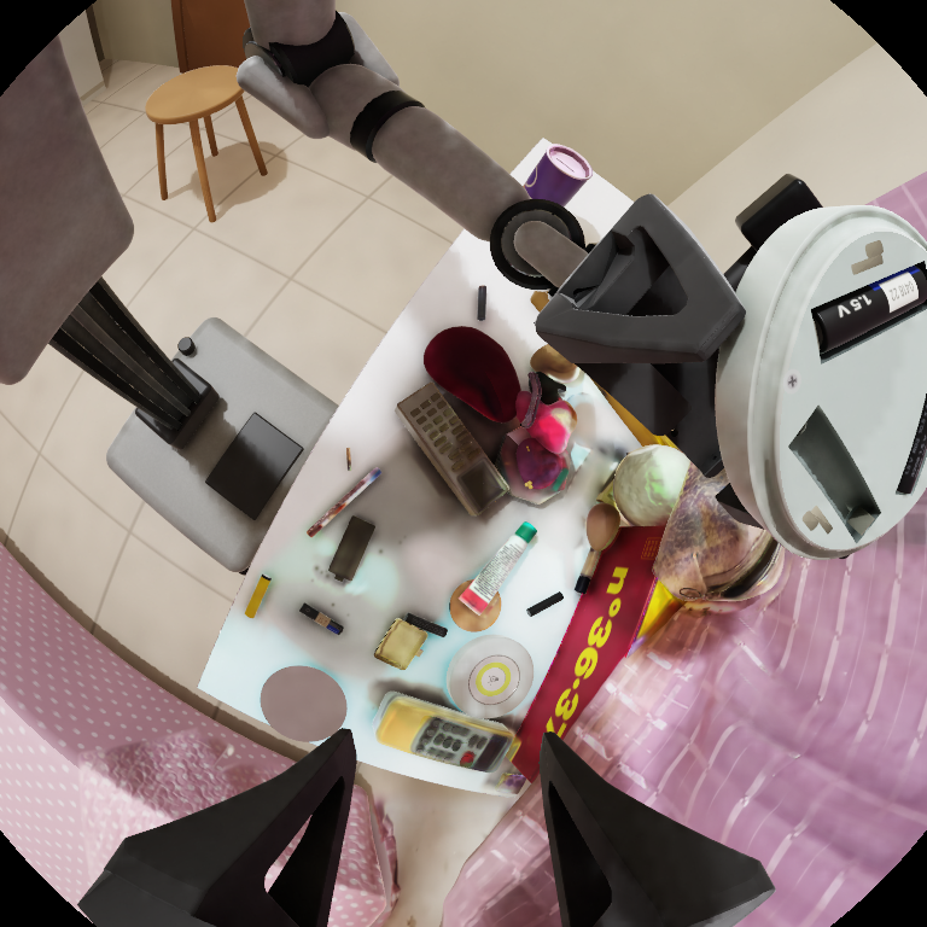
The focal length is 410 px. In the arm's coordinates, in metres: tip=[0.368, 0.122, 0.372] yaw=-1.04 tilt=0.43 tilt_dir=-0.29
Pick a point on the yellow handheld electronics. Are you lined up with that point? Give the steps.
Yellow handheld electronics: pixel (467, 738)
Spot straight below the gripper: (364, 592)
Offset right in the image ≈ 0.092 m
Offset up in the image ≈ -0.152 m
Image right, in the arm's axes = (cos(yaw), sin(yaw)) = (cos(-1.04), sin(-1.04)) = (0.506, -0.862)
Image up, in the arm's axes = (-sin(yaw), cos(yaw)) = (0.862, 0.506)
Move = offset right × image right + offset up × image up = 0.092 × (0.506, -0.862) + (-0.152) × (0.862, 0.506) = (-0.084, -0.156) m
Goal = tip + move = (0.368, 0.122) + (-0.084, -0.156) = (0.284, -0.034) m
Distance to move = √((-0.084)² + (-0.156)²) = 0.177 m
Lined up (within 0.02 m)? 0.177 ≥ 0.02, so no
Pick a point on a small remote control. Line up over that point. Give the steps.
Small remote control: pixel (471, 470)
Spot straight below the gripper: (364, 592)
Offset right in the image ≈ 0.100 m
Offset up in the image ≈ 0.119 m
Image right, in the arm's axes = (cos(yaw), sin(yaw)) = (cos(-1.04), sin(-1.04)) = (0.506, -0.862)
Image up, in the arm's axes = (-sin(yaw), cos(yaw)) = (0.862, 0.506)
Move = offset right × image right + offset up × image up = 0.100 × (0.506, -0.862) + 0.119 × (0.862, 0.506) = (0.153, -0.026) m
Goal = tip + move = (0.368, 0.122) + (0.153, -0.026) = (0.521, 0.096) m
Distance to move = √(0.153² + (-0.026)²) = 0.155 m
Lined up before moving (within 0.02 m)? 0.155 ≥ 0.02, so no
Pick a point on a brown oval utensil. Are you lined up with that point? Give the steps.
Brown oval utensil: pixel (604, 525)
Spot straight below the gripper: (364, 592)
Offset right in the image ≈ 0.248 m
Offset up in the image ≈ 0.062 m
Image right, in the arm's axes = (cos(yaw), sin(yaw)) = (cos(-1.04), sin(-1.04)) = (0.506, -0.862)
Image up, in the arm's axes = (-sin(yaw), cos(yaw)) = (0.862, 0.506)
Move = offset right × image right + offset up × image up = 0.248 × (0.506, -0.862) + 0.062 × (0.862, 0.506) = (0.179, -0.182) m
Goal = tip + move = (0.368, 0.122) + (0.179, -0.182) = (0.547, -0.060) m
Distance to move = √(0.179² + (-0.182)²) = 0.255 m
Lined up (within 0.02 m)? 0.255 ≥ 0.02, so no
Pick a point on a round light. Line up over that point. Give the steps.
Round light: pixel (484, 676)
Spot straight below the gripper: (364, 592)
Offset right in the image ≈ 0.112 m
Offset up in the image ≈ -0.088 m
Image right, in the arm's axes = (cos(yaw), sin(yaw)) = (cos(-1.04), sin(-1.04)) = (0.506, -0.862)
Image up, in the arm's axes = (-sin(yaw), cos(yaw)) = (0.862, 0.506)
Move = offset right × image right + offset up × image up = 0.112 × (0.506, -0.862) + (-0.088) × (0.862, 0.506) = (-0.019, -0.141) m
Goal = tip + move = (0.368, 0.122) + (-0.019, -0.141) = (0.349, -0.019) m
Distance to move = √((-0.019)² + (-0.141)²) = 0.142 m
Lined up before moving (within 0.02 m)? 0.142 ≥ 0.02, so no
